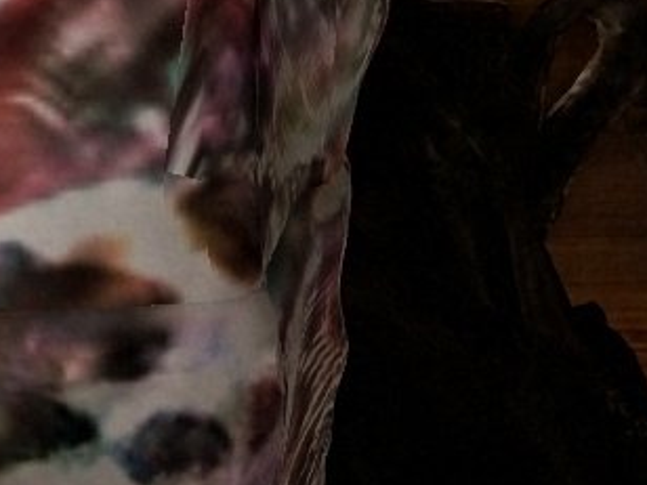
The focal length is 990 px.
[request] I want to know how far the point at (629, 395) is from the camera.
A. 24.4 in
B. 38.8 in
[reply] A.
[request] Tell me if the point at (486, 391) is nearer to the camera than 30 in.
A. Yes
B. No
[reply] A.
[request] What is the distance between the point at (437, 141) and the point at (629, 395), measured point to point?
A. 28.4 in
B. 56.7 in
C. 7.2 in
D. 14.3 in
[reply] D.
